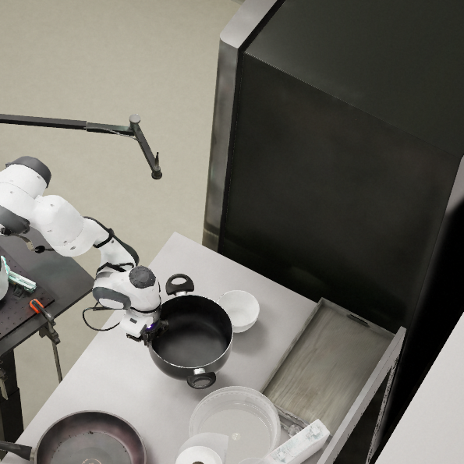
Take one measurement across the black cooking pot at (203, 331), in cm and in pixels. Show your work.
Real size ~ 26.0 cm
Edges: (180, 380), (204, 296)
Apparent size = sqrt((204 - 180)**2 + (380 - 296)**2) = 87 px
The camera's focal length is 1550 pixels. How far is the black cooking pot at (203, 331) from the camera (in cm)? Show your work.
Depth = focal length * real size / apparent size = 1550 * 26.0 / 87 = 463.2 cm
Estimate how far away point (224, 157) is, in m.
4.570
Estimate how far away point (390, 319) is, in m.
4.758
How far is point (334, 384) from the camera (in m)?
4.604
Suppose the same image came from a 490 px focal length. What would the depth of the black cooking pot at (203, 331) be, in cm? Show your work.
Depth = focal length * real size / apparent size = 490 * 26.0 / 87 = 146.4 cm
